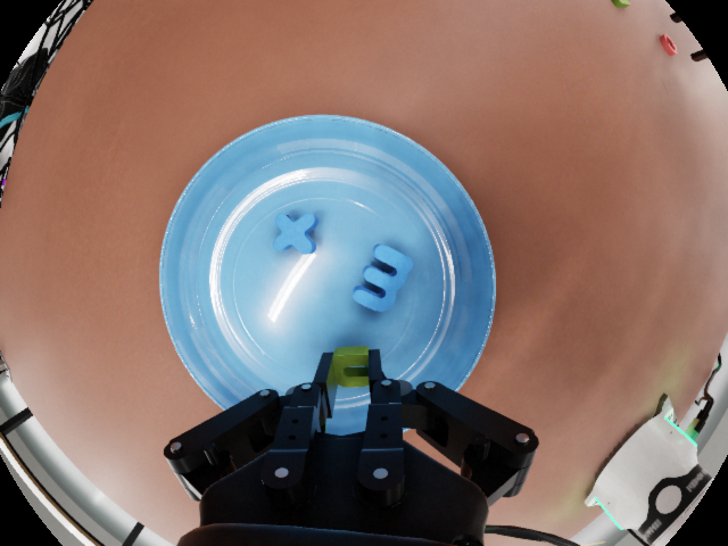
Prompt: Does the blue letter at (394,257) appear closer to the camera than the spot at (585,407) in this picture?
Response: Yes

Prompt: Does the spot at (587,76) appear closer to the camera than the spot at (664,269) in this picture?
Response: Yes

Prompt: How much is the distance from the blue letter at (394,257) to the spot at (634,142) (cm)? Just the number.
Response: 25.9

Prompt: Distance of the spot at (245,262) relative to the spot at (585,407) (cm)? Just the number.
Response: 32.6

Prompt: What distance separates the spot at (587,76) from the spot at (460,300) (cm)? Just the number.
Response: 23.1

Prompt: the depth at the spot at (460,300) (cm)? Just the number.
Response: 16.4

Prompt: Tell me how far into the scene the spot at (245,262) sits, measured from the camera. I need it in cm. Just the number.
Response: 16.5

